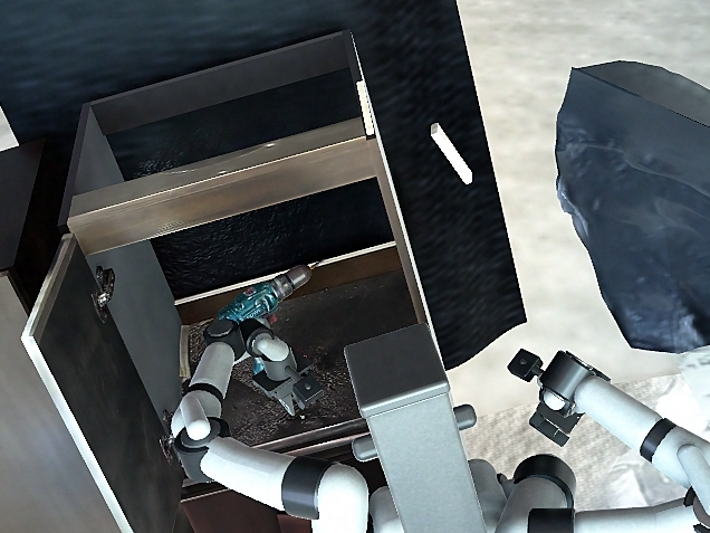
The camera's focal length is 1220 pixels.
How far is the open dark cabinet door at (108, 416) located from the cordless drill at (247, 303)?
A. 1.99m
B. 0.69m
C. 0.40m
D. 1.17m
-> C
Camera-to-cordless drill at (247, 303) range?
A. 11.93m
B. 3.97m
C. 6.88m
D. 2.29m
-> D
If I'm looking through this camera, how far away is pixel (447, 484)?
A. 1.51m
B. 5.46m
C. 2.87m
-> A
depth of the open dark cabinet door at (108, 416)
A. 2.83m
B. 1.98m
C. 4.03m
D. 1.39m
-> B
Would you say pixel (304, 273) sits under 1m away from the camera?
A. No
B. Yes
-> A
Looking at this photo, what's the depth of pixel (453, 526)?
A. 1.55m
B. 5.74m
C. 11.06m
D. 2.98m
-> A
Judge whether pixel (92, 324) lies more than 1.1m away from the camera.
A. No
B. Yes
-> B
Identify the one closer to the camera: pixel (140, 439) or pixel (443, 505).
A. pixel (443, 505)
B. pixel (140, 439)
-> A
